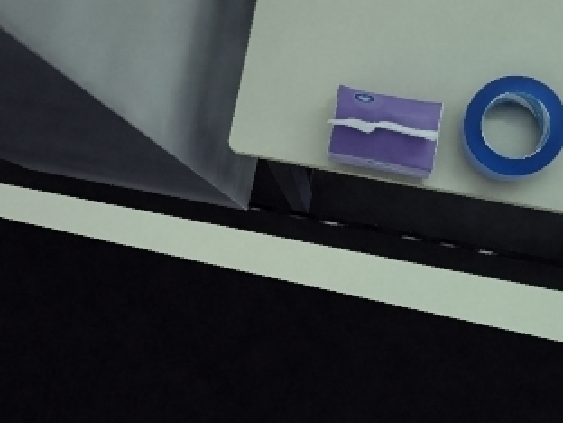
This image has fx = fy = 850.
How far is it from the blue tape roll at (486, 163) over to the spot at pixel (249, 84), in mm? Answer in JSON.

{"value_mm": 310}

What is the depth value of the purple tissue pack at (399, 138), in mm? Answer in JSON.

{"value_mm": 998}

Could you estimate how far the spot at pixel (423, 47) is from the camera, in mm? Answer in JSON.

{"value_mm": 1077}

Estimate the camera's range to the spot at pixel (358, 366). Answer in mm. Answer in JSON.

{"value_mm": 1804}

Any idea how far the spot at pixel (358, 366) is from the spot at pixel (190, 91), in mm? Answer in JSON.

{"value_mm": 859}

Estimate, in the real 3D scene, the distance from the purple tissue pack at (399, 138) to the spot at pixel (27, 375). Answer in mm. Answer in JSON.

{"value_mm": 1191}

